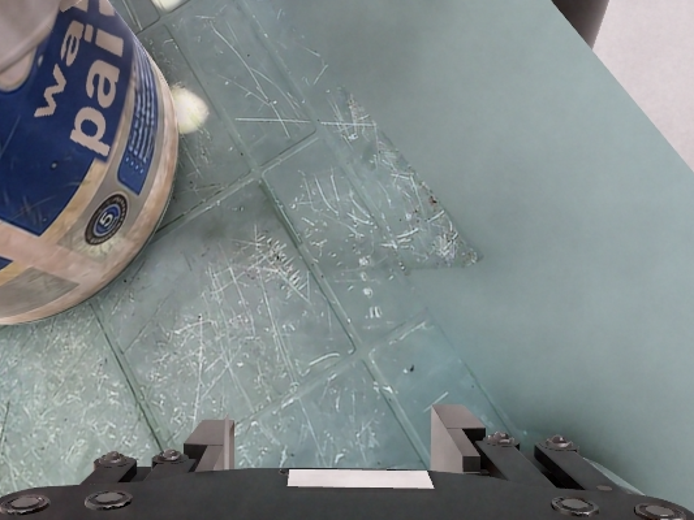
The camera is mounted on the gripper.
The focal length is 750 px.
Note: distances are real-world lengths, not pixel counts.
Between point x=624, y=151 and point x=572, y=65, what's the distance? about 2.0 in
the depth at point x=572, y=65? about 15.0 in
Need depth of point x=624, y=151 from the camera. about 14.5 in
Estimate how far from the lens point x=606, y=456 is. about 13.4 in
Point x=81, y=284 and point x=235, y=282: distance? about 3.0 in
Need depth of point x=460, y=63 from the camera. about 15.4 in
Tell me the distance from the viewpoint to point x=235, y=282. about 15.2 in
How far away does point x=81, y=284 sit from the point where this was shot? about 14.6 in
